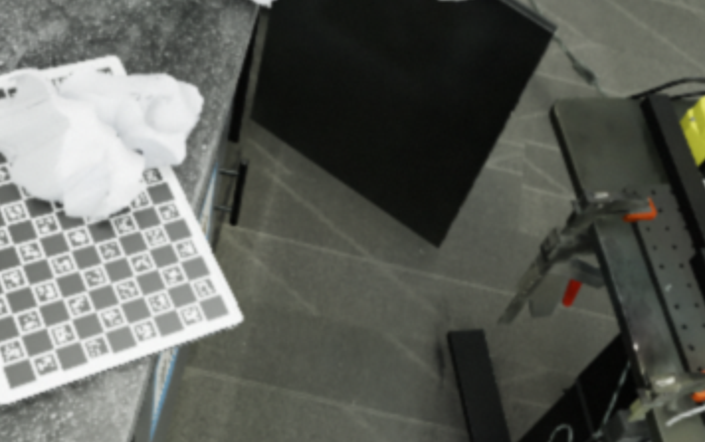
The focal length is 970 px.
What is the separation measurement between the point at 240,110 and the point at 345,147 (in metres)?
0.24

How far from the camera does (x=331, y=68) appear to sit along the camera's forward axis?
1677mm

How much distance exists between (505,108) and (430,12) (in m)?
0.19

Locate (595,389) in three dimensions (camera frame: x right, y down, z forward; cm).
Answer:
(33.0, 22.9, 130.2)

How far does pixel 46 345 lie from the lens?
29.79 inches

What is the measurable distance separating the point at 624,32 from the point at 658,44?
9.2 centimetres

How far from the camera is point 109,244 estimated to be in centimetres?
81.6

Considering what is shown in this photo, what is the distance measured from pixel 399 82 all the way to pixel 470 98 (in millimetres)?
135

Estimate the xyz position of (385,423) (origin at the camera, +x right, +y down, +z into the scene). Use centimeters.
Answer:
(5.9, 36.3, 172.6)

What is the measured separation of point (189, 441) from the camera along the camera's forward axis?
1633 mm

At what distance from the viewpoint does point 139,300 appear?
79.5 cm

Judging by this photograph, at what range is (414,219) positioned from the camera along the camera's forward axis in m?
1.82

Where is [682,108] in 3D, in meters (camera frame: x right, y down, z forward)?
(0.427, -0.146, 1.243)

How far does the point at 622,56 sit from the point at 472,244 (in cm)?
74.3

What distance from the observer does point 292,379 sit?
68.23 inches

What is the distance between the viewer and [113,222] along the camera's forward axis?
0.83m

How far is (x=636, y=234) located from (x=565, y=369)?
814mm

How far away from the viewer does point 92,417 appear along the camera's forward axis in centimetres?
74.5
